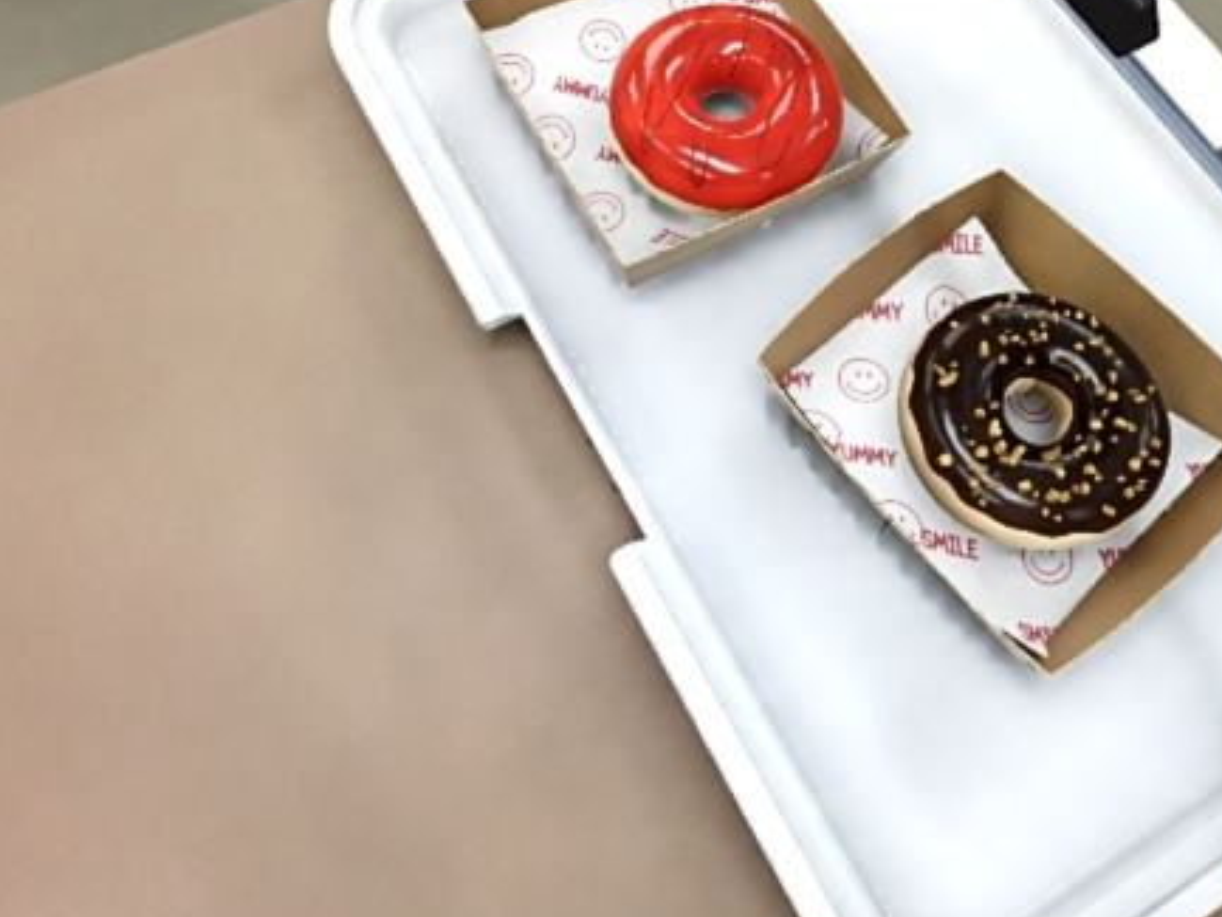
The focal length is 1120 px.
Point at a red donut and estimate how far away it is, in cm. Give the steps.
Pixel: (740, 57)
Edges: (618, 155), (826, 59)
Size in pixels = sqrt((826 - 618)^2 + (155 - 59)^2) = 229 px
Physical size: about 9.0 cm
Depth = focal length * physical size / size in pixels = 1120 * 9.0 / 229 = 44.0 cm
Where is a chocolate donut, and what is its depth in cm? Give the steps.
Pixel: (1096, 376)
Edges: (934, 324), (1131, 521)
Size in pixels = sqrt((1131 - 934)^2 + (521 - 324)^2) = 279 px
Physical size: about 9.3 cm
Depth = focal length * physical size / size in pixels = 1120 * 9.3 / 279 = 37.3 cm
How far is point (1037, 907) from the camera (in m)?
0.346
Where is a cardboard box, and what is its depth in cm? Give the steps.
Pixel: (1155, 562)
Edges: (865, 251), (1185, 571)
Size in pixels = sqrt((1185 - 865)^2 + (571 - 251)^2) = 453 px
Physical size: about 15.4 cm
Depth = focal length * physical size / size in pixels = 1120 * 15.4 / 453 = 38.1 cm
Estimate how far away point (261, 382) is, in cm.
41.5
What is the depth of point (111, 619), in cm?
37.6
